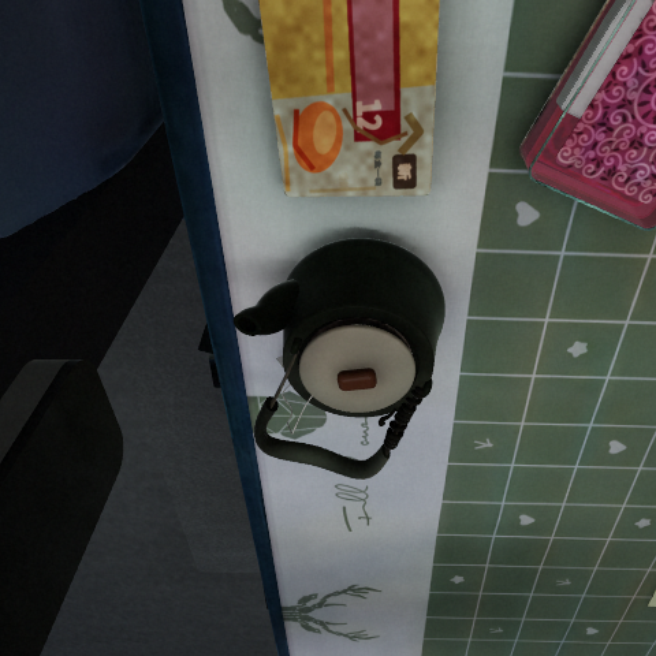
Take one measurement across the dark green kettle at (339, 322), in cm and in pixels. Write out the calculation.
Real span: about 13.1 cm
Edges: (304, 464), (361, 238)
Apparent span = sqrt((361 - 304)^2 + (464 - 238)^2) = 233 px
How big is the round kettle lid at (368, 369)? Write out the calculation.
Real span: about 5.9 cm
Edges: (299, 369), (415, 369)
Apparent span = 415 - 299 = 116 px
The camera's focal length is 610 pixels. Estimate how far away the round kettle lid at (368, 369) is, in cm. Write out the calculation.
Depth = focal length * real span / apparent span = 610 * 5.9 / 116 = 31.0 cm
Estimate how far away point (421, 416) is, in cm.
43.5
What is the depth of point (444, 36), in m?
0.28
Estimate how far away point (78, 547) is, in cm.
8.2
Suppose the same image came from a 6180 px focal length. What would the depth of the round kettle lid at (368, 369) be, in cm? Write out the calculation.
Depth = focal length * real span / apparent span = 6180 * 5.9 / 116 = 314.3 cm
